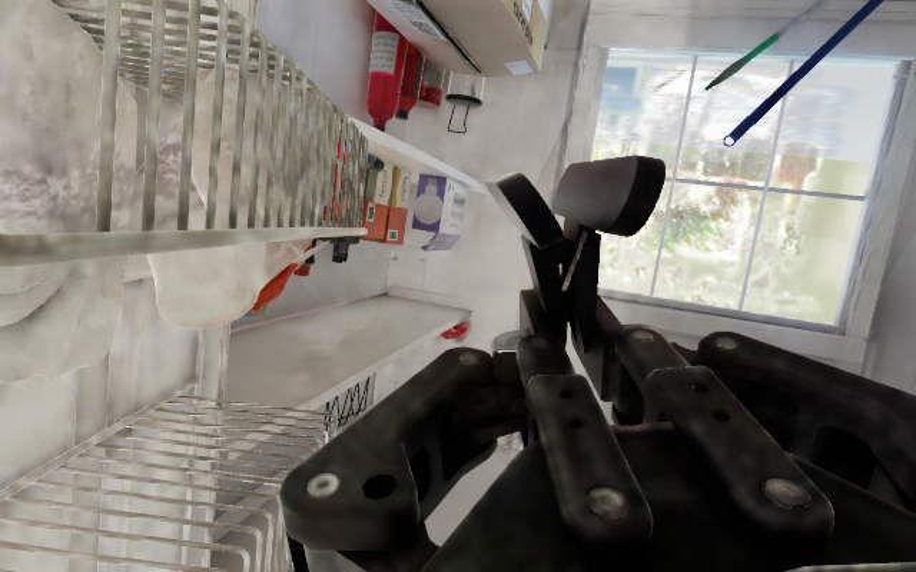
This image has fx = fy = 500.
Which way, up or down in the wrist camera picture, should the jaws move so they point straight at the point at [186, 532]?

Down

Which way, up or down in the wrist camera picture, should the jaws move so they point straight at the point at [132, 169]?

Up

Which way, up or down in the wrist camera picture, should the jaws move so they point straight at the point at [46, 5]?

Up

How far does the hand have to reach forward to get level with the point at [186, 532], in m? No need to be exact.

Approx. 0.14 meters

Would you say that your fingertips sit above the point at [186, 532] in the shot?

Yes

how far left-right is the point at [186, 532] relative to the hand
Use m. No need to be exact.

Left 0.24 meters

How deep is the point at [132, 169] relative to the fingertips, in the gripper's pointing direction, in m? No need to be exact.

Approx. 0.05 meters

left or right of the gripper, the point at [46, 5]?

Left

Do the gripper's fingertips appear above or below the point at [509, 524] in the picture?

Above

